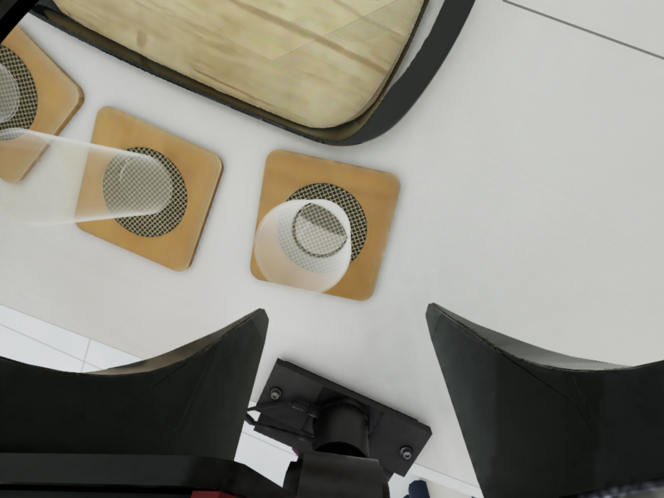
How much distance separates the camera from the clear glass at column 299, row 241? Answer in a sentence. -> That's 307 millimeters.
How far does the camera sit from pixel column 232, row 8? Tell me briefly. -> 270 millimeters.
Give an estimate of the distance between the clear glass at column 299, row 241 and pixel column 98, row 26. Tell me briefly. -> Just about 304 millimeters.
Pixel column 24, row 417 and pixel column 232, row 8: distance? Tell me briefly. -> About 353 millimeters.
